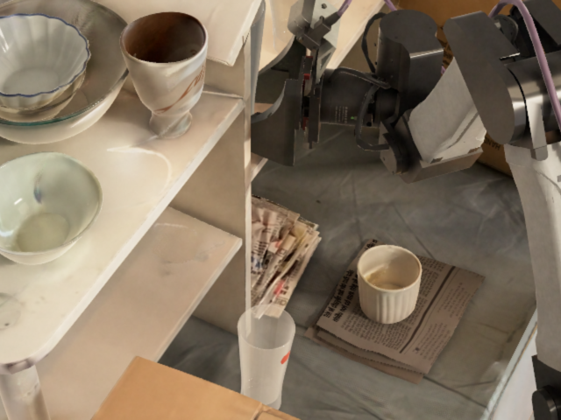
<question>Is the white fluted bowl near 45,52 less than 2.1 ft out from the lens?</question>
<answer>no</answer>
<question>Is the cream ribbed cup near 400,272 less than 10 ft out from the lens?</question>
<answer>yes</answer>
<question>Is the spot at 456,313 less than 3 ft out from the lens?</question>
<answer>no</answer>
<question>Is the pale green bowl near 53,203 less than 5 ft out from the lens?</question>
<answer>yes</answer>
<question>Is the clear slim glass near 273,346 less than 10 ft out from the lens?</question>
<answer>yes</answer>
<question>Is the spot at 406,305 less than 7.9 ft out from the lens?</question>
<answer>yes</answer>
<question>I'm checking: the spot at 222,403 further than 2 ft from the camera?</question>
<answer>yes</answer>
